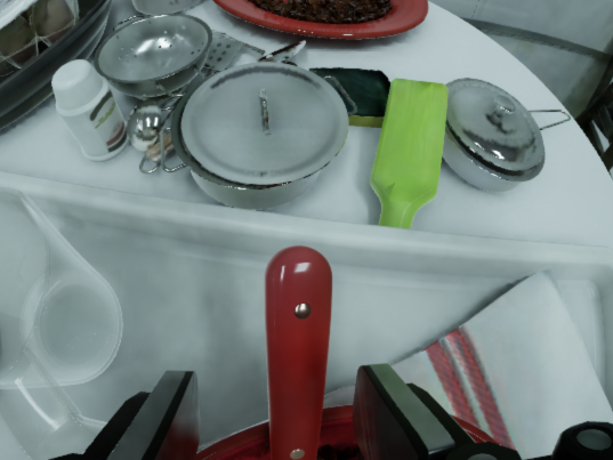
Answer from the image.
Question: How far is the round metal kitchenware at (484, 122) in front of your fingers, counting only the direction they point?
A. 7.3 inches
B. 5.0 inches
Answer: B

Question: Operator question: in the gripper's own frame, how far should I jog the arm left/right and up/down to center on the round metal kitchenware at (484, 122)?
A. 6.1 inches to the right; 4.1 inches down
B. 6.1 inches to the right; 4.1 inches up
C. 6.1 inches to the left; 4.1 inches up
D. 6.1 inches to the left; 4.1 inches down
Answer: B

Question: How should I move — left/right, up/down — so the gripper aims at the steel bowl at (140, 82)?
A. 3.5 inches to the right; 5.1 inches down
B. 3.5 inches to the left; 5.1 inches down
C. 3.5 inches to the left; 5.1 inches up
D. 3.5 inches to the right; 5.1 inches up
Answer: C

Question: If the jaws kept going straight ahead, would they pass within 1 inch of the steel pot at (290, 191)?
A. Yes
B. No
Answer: B

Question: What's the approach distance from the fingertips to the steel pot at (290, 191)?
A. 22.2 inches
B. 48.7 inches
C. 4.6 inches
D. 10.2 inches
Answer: C

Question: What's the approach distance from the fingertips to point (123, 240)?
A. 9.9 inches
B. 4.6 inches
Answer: B

